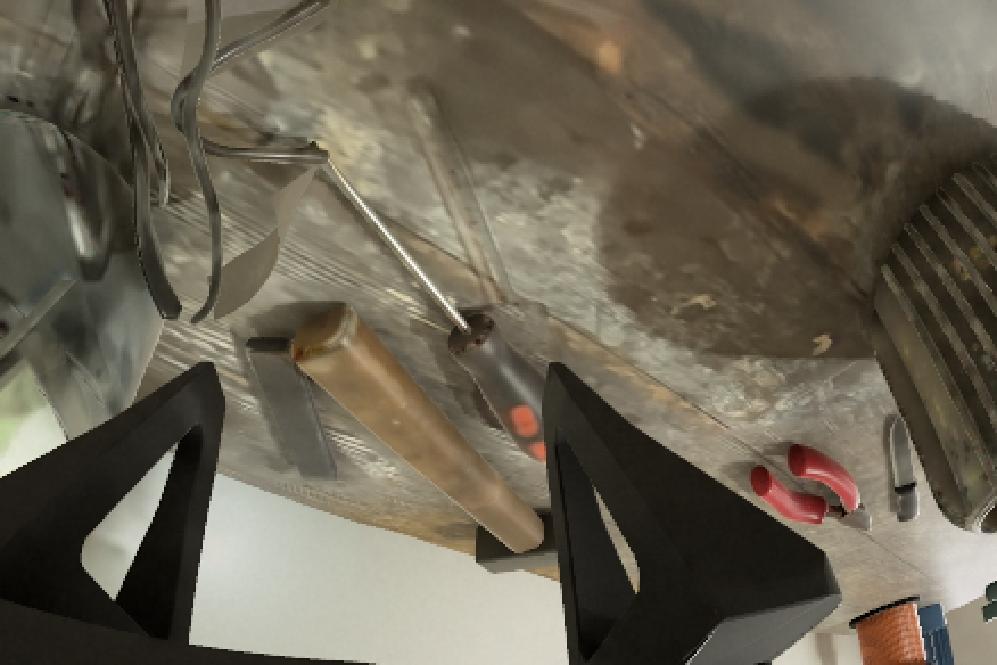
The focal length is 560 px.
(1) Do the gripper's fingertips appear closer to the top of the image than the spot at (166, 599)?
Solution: Yes.
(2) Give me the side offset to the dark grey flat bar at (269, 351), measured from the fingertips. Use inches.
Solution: Left by 2.7 inches.
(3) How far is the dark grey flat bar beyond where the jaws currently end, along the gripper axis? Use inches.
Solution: 4.4 inches.
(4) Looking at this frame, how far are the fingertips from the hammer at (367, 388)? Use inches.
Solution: 5.1 inches.
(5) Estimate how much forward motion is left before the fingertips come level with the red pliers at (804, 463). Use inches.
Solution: 3.8 inches.
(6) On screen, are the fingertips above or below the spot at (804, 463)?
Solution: Above.
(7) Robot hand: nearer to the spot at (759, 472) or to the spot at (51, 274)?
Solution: The spot at (51, 274).
